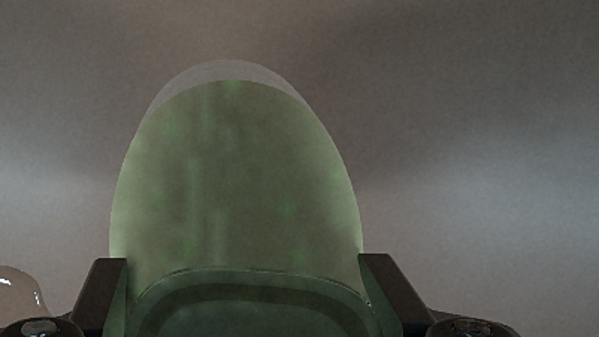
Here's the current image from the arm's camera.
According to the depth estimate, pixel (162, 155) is 0.186m from the camera.
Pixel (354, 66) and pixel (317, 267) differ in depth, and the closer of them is pixel (317, 267).
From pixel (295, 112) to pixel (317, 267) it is 0.112m.
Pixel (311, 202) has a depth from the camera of 0.155m.
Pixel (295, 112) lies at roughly 0.230m from the camera.
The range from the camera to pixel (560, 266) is 0.376m.
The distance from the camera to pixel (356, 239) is 0.163m.
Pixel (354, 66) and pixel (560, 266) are 0.131m apart.
